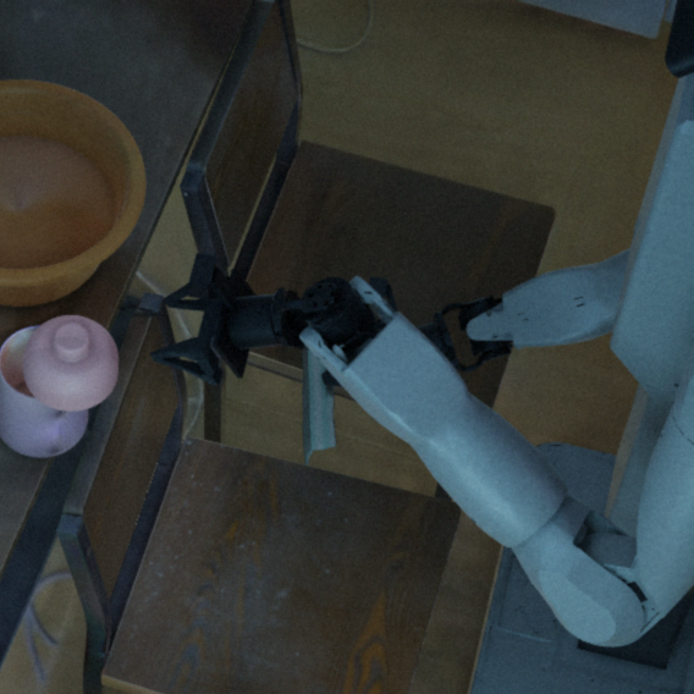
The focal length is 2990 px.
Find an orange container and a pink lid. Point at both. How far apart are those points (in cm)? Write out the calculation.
Orange container: pixel (50, 148), depth ~ 365.9 cm
Pink lid: pixel (73, 376), depth ~ 333.4 cm
Difference in the image plane ~ 28.6 cm
Depth difference = 365.9 - 333.4 = 32.5 cm
Total distance = sqrt(difference in the image plane**2 + depth difference**2) = sqrt(28.6**2 + 32.5**2) = 43.3 cm
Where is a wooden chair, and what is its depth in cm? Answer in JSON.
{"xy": [264, 556], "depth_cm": 382.2}
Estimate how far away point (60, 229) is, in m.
3.597
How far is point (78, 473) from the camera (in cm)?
349.6
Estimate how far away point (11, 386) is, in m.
3.385
